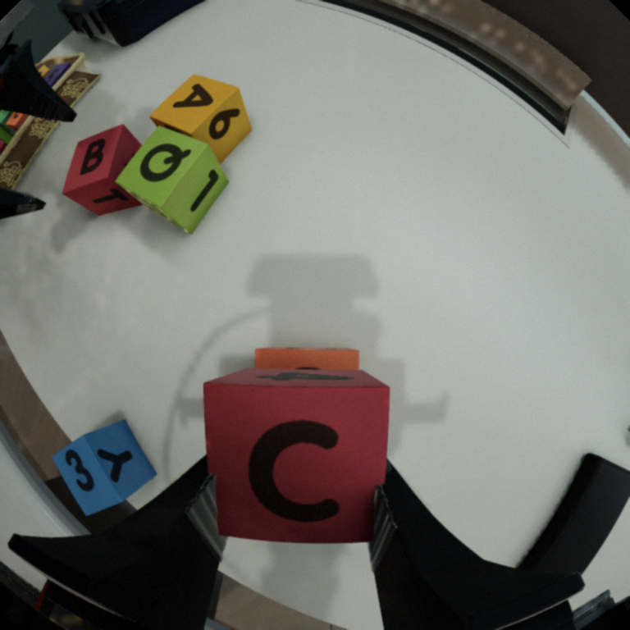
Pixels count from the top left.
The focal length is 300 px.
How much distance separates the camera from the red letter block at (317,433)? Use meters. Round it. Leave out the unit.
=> 0.07
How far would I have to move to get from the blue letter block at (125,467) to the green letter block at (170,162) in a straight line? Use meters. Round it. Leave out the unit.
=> 0.20
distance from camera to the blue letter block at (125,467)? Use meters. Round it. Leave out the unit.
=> 0.16
